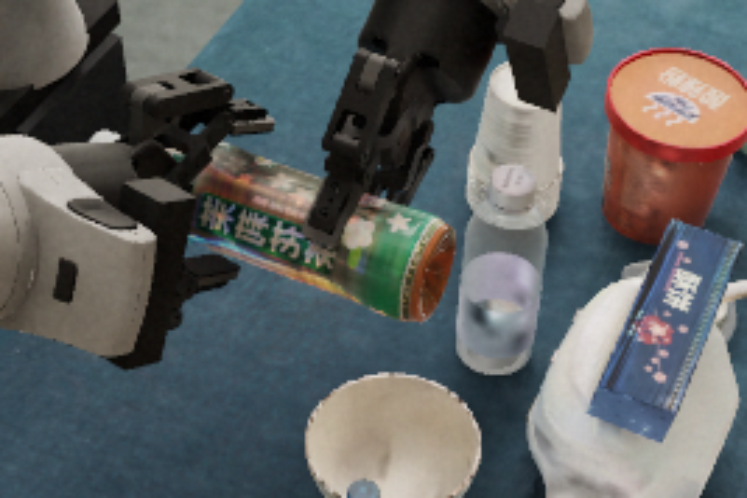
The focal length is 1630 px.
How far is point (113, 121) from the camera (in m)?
1.423
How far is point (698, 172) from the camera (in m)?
1.238
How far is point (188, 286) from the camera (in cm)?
92.7
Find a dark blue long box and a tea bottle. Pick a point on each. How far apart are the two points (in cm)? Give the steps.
Dark blue long box: at (639, 379), depth ~ 101.4 cm
Tea bottle: at (384, 244), depth ~ 90.3 cm
Offset across the image ~ 16.0 cm
Depth offset = 101.4 - 90.3 = 11.1 cm
Straight-line distance = sqrt(offset across the image**2 + depth offset**2) = sqrt(16.0**2 + 11.1**2) = 19.5 cm
